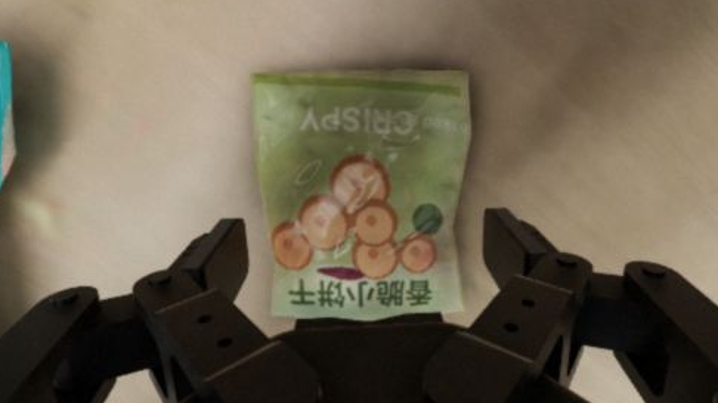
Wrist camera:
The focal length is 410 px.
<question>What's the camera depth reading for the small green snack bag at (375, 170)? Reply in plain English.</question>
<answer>Looks like 0.161 m.</answer>
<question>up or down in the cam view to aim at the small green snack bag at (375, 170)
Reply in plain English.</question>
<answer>It's up.</answer>
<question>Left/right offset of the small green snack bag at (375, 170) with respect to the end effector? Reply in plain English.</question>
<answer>Roughly 0.004 m right.</answer>
